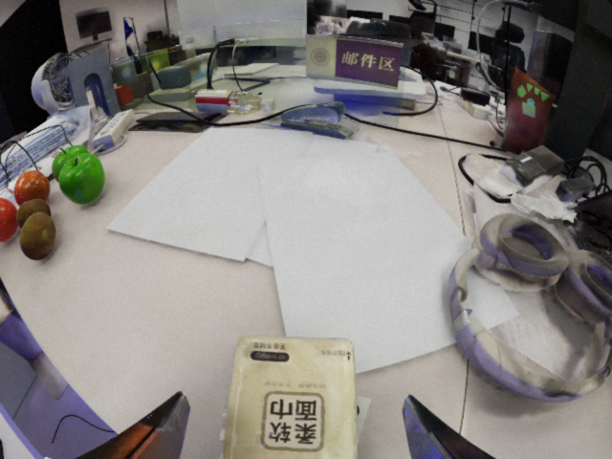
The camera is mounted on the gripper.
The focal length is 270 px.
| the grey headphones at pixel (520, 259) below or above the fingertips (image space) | above |
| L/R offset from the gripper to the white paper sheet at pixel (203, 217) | left: 11.4 cm |
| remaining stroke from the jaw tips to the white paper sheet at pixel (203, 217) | 22.8 cm |
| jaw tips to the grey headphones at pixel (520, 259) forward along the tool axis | 11.5 cm |
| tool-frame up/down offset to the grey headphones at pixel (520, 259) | up: 1.4 cm |
